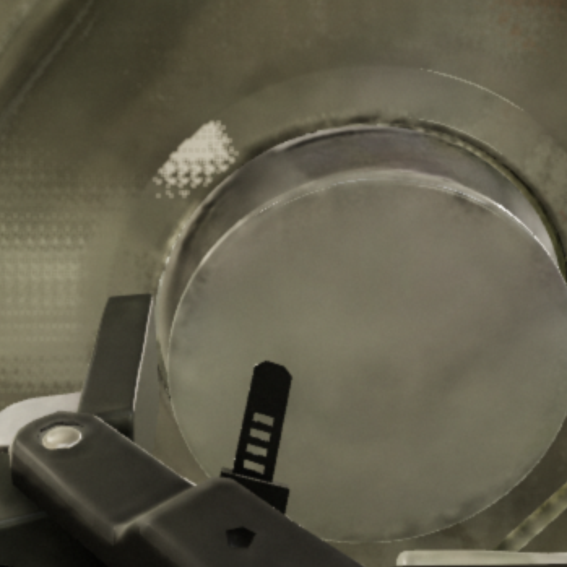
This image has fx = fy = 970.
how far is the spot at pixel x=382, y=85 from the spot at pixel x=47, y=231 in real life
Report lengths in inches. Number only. 3.3
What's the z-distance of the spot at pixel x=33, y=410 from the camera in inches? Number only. 5.0
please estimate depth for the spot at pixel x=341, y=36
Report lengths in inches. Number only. 8.2
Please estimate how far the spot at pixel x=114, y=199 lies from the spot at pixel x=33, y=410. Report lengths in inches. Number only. 4.0
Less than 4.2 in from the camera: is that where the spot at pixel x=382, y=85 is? no
